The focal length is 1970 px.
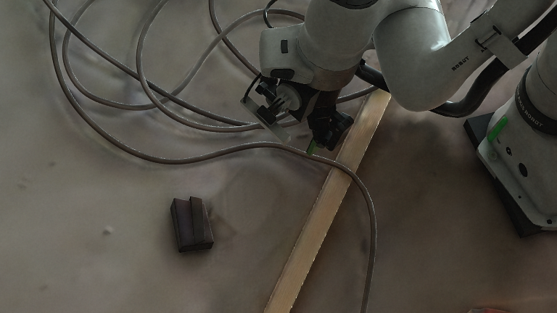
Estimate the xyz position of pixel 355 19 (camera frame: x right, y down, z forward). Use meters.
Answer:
(0.094, -0.170, 2.437)

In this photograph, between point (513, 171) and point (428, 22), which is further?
point (513, 171)

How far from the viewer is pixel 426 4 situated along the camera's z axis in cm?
249.0

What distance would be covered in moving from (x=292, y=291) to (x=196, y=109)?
32.3 centimetres

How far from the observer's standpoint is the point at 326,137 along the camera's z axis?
8.777 ft

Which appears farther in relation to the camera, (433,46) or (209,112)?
(209,112)

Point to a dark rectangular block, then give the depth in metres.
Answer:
(185, 219), 2.768 metres

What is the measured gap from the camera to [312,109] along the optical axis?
261.0 centimetres

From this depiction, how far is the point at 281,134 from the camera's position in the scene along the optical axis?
2.55 metres

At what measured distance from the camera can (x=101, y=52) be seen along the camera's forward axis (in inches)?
114.14

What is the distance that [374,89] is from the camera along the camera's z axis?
295.8cm

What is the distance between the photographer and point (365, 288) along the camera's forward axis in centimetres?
279.1

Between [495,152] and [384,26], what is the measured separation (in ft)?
1.71

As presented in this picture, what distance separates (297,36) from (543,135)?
1.610 ft

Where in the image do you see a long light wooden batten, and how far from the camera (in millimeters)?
(303, 249), 2789 millimeters

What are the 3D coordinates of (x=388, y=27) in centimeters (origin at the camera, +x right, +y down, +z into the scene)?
(13.8, -16.3, 248.1)

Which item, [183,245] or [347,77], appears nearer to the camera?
[347,77]

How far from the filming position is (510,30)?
2414mm

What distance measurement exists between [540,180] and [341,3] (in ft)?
1.90
